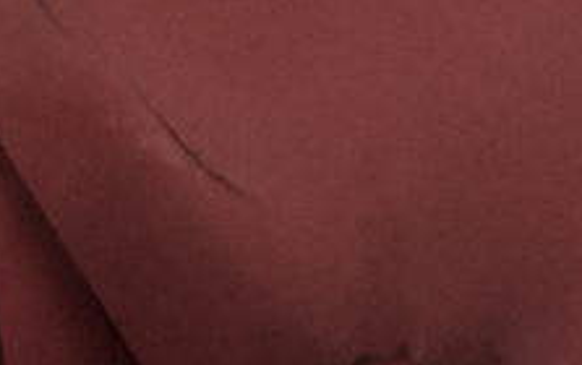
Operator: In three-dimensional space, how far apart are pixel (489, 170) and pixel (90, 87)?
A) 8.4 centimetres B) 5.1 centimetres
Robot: B) 5.1 centimetres
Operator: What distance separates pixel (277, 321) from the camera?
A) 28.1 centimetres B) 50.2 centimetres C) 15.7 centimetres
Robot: C) 15.7 centimetres
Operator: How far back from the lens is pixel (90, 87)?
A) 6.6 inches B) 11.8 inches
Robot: A) 6.6 inches
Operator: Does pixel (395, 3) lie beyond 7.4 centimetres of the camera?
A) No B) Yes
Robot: B) Yes
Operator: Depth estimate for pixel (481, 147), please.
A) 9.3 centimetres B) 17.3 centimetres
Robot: B) 17.3 centimetres
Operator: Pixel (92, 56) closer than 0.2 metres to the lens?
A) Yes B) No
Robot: A) Yes
